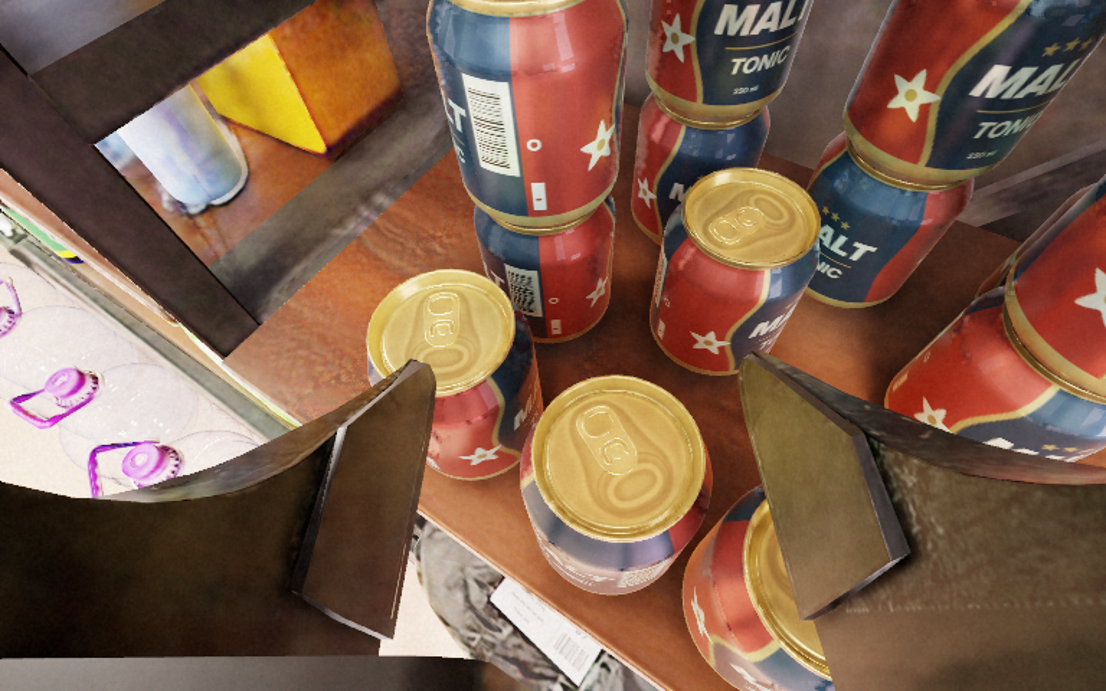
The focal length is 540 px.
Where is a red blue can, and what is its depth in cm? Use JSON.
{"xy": [743, 244], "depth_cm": 21.6}
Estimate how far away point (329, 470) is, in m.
0.096
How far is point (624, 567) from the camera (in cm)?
16.7
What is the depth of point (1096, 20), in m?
0.161
